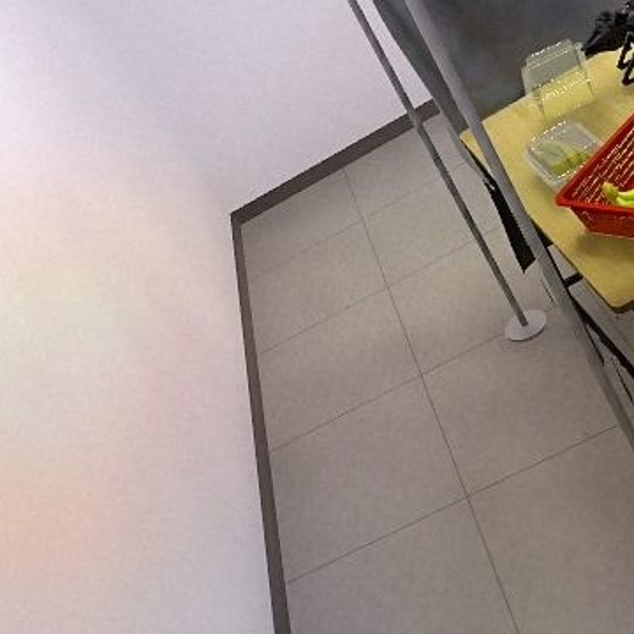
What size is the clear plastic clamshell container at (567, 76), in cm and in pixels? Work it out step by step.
Actual span ≈ 15.6 cm
Opposite edges: (524, 93), (587, 67)
Span in pixels = sqrt((587 - 524)^2 + (93 - 67)^2) = 68 px
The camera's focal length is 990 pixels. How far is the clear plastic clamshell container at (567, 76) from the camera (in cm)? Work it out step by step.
Distance = focal length * actual span / span in pixels = 990 * 15.6 / 68 = 227.1 cm
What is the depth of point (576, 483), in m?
2.578
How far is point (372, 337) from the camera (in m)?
3.581
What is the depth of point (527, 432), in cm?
281.2
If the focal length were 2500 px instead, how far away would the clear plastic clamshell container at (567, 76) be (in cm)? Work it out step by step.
Distance = focal length * actual span / span in pixels = 2500 * 15.6 / 68 = 573.5 cm
